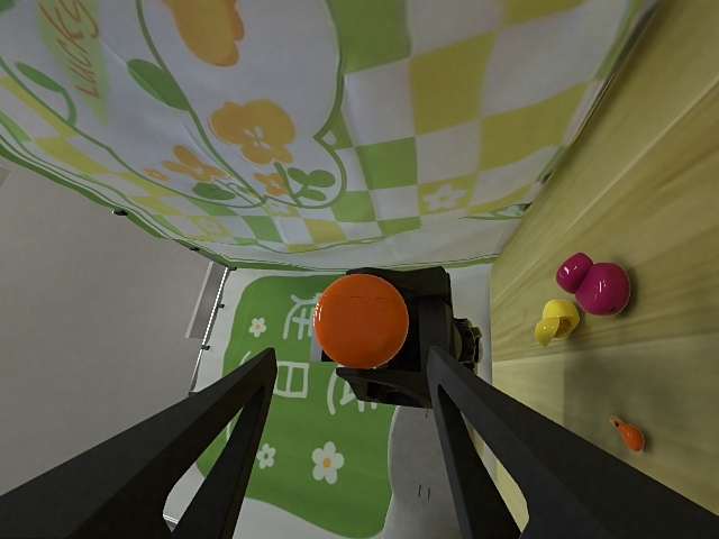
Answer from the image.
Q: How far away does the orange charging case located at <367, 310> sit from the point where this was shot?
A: Depth: 5.0 inches.
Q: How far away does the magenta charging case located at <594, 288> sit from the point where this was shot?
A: Depth: 8.7 inches.
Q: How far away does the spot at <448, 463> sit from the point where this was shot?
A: Depth: 3.4 inches.
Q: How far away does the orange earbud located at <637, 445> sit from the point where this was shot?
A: Depth: 7.4 inches.
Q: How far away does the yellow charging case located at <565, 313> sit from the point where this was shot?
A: Depth: 11.0 inches.
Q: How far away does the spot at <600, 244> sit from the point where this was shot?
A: Depth: 10.0 inches.
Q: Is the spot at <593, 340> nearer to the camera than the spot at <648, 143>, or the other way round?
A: The spot at <648, 143> is closer to the camera.
